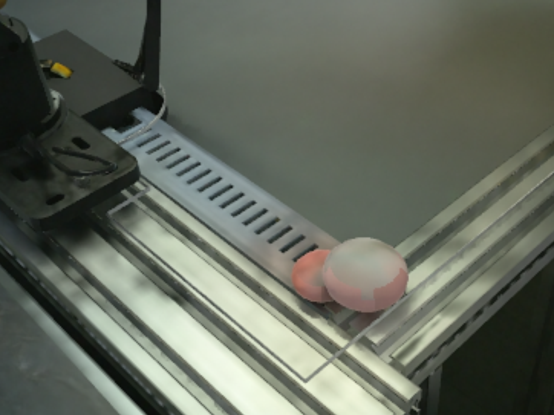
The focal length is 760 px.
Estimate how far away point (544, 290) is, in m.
0.562
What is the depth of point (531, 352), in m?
0.613
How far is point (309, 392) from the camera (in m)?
0.371
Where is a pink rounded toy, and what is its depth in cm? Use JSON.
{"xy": [363, 284], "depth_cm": 37.9}
